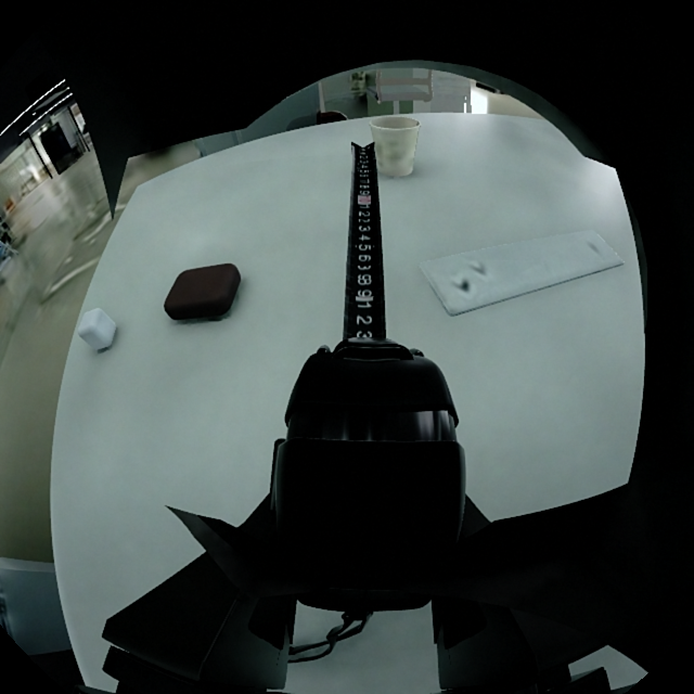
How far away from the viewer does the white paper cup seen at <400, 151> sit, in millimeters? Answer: 361 mm
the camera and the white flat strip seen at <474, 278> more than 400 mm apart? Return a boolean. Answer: false
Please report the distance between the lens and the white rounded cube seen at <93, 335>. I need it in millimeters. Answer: 253 mm
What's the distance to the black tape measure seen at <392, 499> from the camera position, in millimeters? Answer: 52 mm
